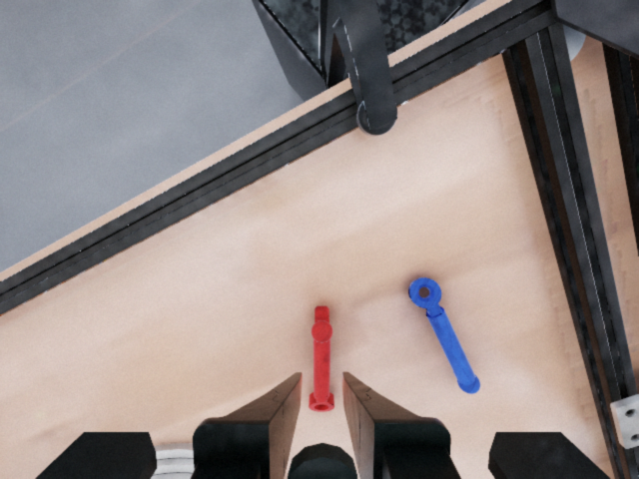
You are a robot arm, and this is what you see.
Is the red rafter at <320, 329> in excess of 8 cm from the lens? -> yes
Estimate the true distance between the blue rafter at <471, 383> and the red rafter at <320, 329>. In centimetres, please. -> ~12.3 cm
The blue rafter at <471, 383> — depth in centimetres? -> The camera is 19.9 cm from the blue rafter at <471, 383>.
What's the distance to point <632, 162> from the camera position in centimetres? -> Roughly 17.0 cm from the viewpoint.
